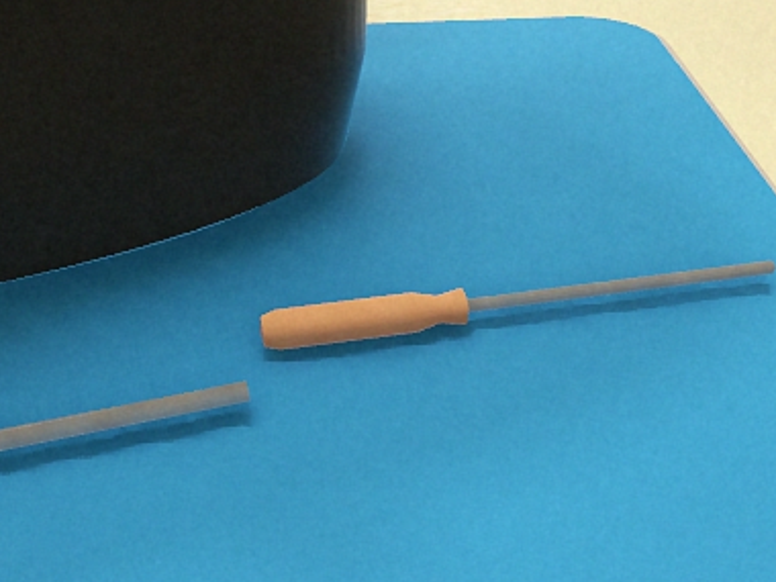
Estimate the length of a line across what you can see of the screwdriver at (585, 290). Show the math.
True size ≈ 17.0 cm
Opposite edges: (259, 332), (775, 267)
Apparent size = √((775 − 259)² + (332 − 267)²) = 520 px
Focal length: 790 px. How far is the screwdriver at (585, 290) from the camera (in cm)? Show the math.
Distance from the camera = focal length × true size ÷ apparent size = 790 × 17.0 ÷ 520 = 25.8 cm
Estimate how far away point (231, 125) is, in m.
0.269
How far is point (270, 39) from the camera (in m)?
0.260
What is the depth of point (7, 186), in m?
0.249
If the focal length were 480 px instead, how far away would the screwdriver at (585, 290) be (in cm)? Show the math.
Distance from the camera = focal length × true size ÷ apparent size = 480 × 17.0 ÷ 520 = 15.7 cm
